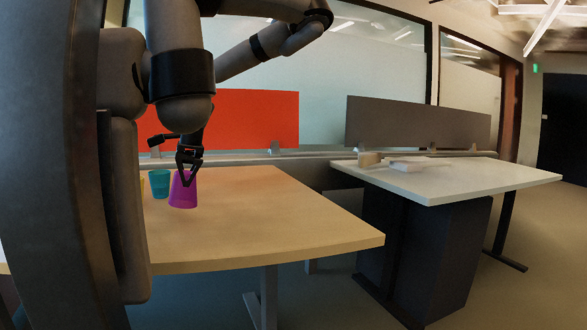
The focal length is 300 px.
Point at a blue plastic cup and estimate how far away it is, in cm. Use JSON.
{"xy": [157, 178], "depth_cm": 86.6}
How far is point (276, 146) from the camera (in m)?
1.58
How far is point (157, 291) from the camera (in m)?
1.52
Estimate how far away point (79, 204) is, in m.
0.22
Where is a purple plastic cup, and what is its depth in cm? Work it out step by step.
Location: (179, 194)
Edge pixels: (170, 187), (196, 193)
Apparent size = √((196 − 170)² + (193 − 187)²) = 27 px
Real size ≈ 6.7 cm
Distance from the camera = focal length × real size ÷ apparent size = 300 × 6.7 ÷ 27 = 74.4 cm
